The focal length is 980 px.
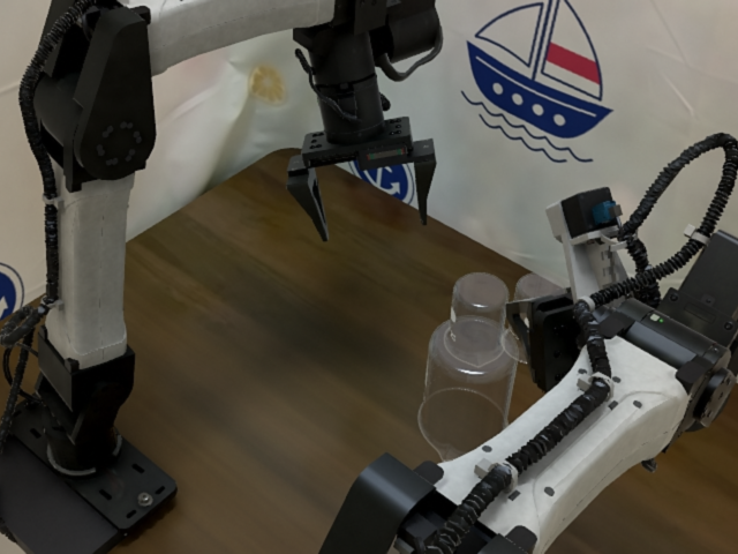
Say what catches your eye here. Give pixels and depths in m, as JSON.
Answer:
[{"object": "clear glass beaker", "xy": [469, 296], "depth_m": 0.889}]

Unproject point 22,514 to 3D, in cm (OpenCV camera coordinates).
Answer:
(-32.7, 22.3, 91.8)

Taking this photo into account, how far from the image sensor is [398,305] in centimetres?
115.5

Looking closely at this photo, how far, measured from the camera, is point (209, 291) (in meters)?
1.166

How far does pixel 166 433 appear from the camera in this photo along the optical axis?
101.1cm

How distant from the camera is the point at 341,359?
1.091m

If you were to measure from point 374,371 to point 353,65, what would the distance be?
363mm

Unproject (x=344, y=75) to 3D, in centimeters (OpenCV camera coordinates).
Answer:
(-2.2, -17.9, 86.6)

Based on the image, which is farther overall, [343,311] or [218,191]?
[218,191]

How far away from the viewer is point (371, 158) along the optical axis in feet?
2.924

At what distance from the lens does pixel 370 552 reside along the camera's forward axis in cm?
43.3

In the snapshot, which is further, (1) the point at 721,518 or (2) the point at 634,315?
(1) the point at 721,518

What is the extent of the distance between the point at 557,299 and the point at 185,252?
612 millimetres

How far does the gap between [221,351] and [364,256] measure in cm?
22.8

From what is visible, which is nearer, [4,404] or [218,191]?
[4,404]

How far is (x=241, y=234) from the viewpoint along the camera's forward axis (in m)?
1.242

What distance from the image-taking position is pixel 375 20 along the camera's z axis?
837mm

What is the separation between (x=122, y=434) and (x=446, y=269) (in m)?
0.436
